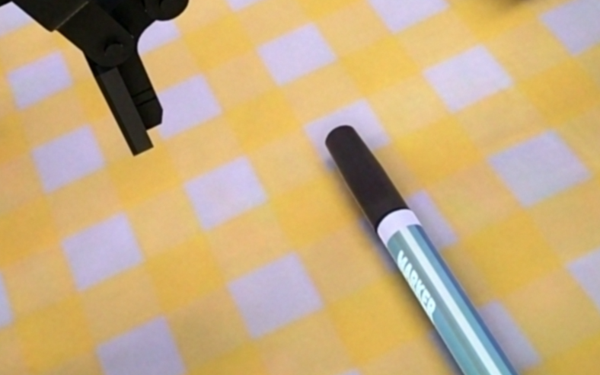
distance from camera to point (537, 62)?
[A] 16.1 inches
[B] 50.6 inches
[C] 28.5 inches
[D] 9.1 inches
[A] 16.1 inches
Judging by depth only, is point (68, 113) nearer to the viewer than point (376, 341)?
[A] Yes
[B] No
[B] No
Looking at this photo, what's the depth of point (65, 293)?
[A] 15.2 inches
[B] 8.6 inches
[A] 15.2 inches
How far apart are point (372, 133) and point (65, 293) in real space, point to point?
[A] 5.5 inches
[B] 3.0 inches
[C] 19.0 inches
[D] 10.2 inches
[A] 5.5 inches
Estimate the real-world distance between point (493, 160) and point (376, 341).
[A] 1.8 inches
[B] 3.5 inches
[B] 3.5 inches
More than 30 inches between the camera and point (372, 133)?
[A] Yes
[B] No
[B] No
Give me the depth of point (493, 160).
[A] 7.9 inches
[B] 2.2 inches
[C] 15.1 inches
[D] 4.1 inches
[C] 15.1 inches
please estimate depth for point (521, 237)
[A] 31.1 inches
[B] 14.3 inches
[B] 14.3 inches
